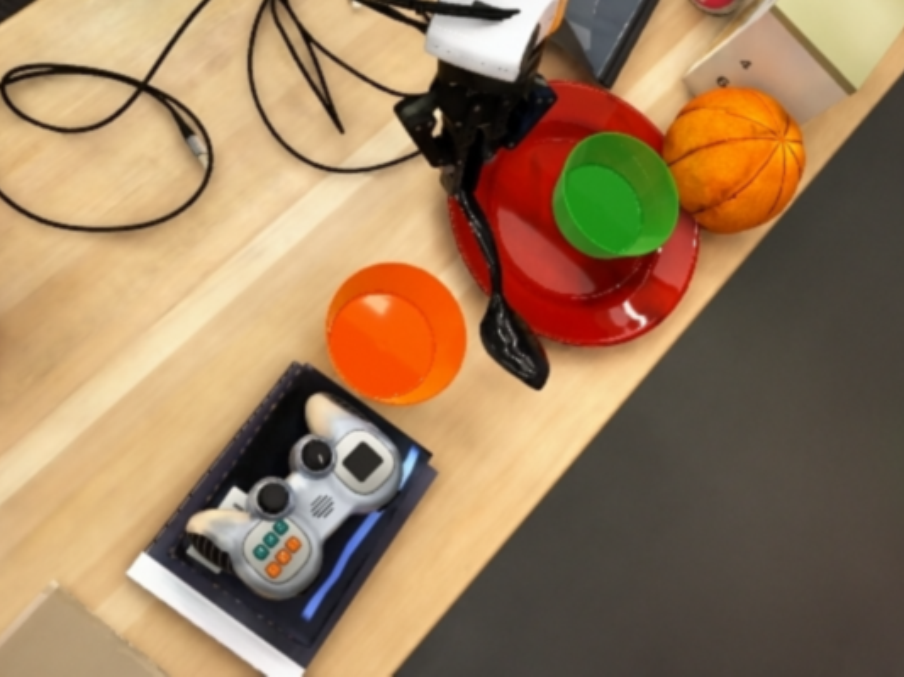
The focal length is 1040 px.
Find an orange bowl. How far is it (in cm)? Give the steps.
Position in the image: (411, 323)
Edges: (396, 262), (396, 405)
Span in the image = 405 - 262 = 143 px
True span ≈ 11.8 cm
Distance from the camera = focal length * true span / span in the image = 1040 * 11.8 / 143 = 85.8 cm
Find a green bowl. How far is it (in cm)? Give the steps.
Position in the image: (592, 202)
Edges: (552, 195), (678, 195)
Span in the image = 678 - 552 = 126 px
True span ≈ 12.0 cm
Distance from the camera = focal length * true span / span in the image = 1040 * 12.0 / 126 = 99.0 cm
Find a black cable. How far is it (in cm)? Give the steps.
Position in the image: (197, 151)
Edges: (87, 66), (145, 227)
Span in the image = sqrt((145 - 87)^2 + (227 - 66)^2) = 171 px
True span ≈ 13.0 cm
Distance from the camera = focal length * true span / span in the image = 1040 * 13.0 / 171 = 79.1 cm
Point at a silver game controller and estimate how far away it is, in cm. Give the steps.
Position in the image: (290, 514)
Edges: (229, 573), (376, 426)
Span in the image = sqrt((376 - 229)^2 + (573 - 426)^2) = 208 px
True span ≈ 14.3 cm
Distance from the camera = focal length * true span / span in the image = 1040 * 14.3 / 208 = 71.5 cm
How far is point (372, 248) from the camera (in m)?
0.905
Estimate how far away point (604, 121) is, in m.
1.000
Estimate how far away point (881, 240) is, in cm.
237.5
